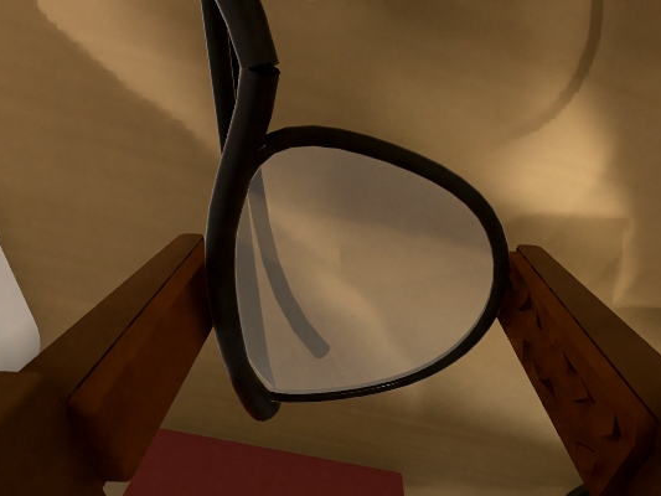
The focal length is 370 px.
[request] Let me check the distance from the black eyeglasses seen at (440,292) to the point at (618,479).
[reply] 0.030 m
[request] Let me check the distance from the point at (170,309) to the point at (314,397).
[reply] 0.041 m
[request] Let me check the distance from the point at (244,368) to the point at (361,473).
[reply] 0.133 m
